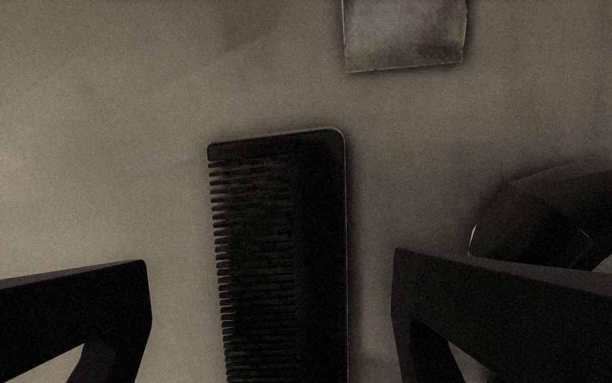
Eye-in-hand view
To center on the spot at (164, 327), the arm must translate left.
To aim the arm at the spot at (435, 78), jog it 3 centimeters right and 4 centimeters up.
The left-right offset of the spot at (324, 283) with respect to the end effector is 1 centimeter right.
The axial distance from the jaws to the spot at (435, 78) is 2 centimeters.
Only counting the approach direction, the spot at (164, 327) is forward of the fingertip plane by 2 centimeters.
